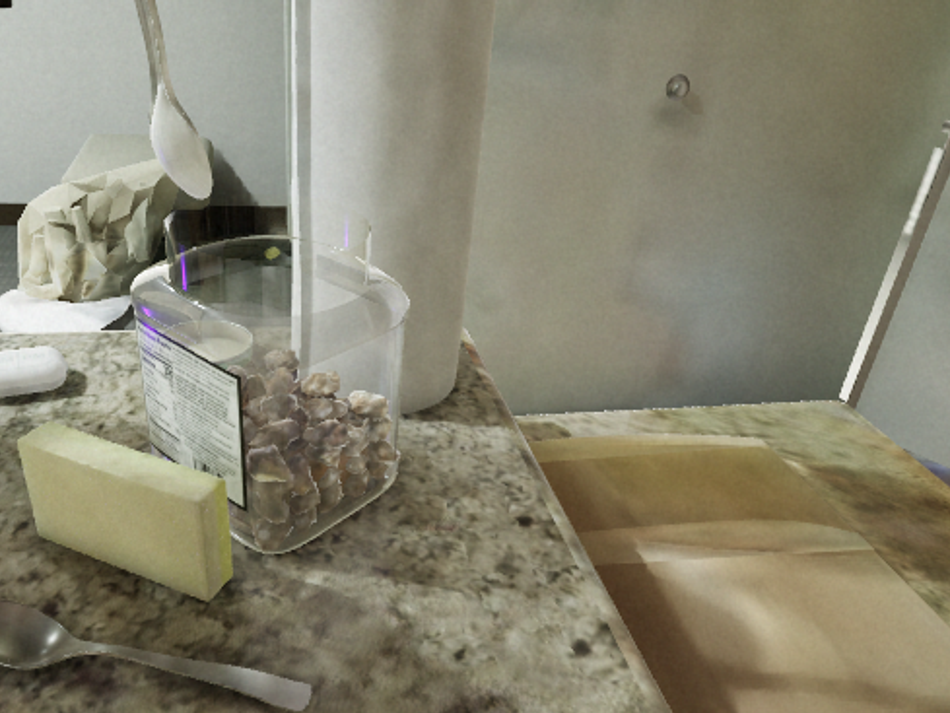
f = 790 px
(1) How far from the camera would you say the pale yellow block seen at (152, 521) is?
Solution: 15.8in
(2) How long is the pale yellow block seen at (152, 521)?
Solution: 4.7in
